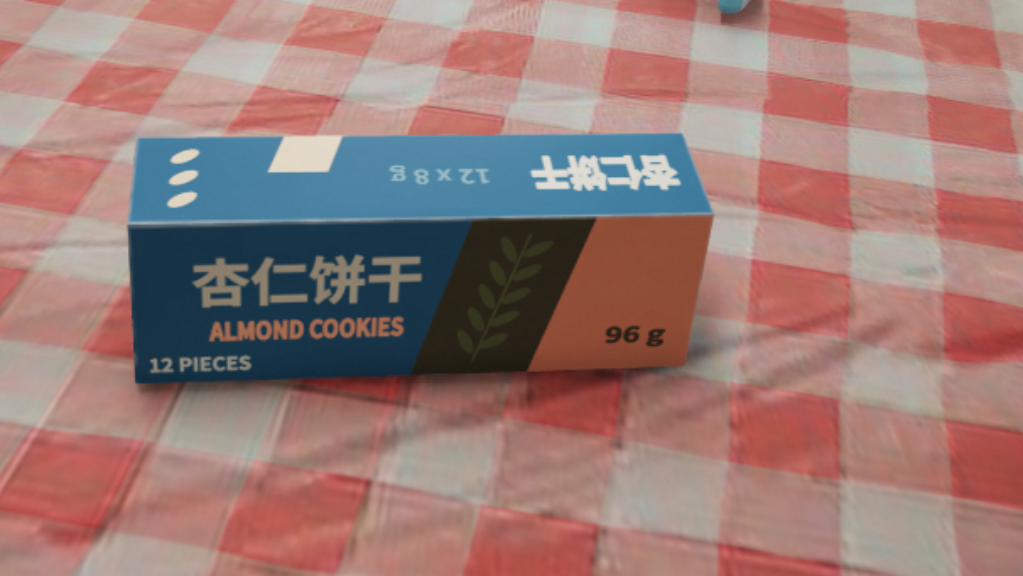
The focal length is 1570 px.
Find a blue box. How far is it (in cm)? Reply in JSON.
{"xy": [630, 210], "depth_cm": 43.8}
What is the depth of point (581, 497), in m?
0.427
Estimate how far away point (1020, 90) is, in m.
0.627
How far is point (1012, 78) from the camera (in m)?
0.635
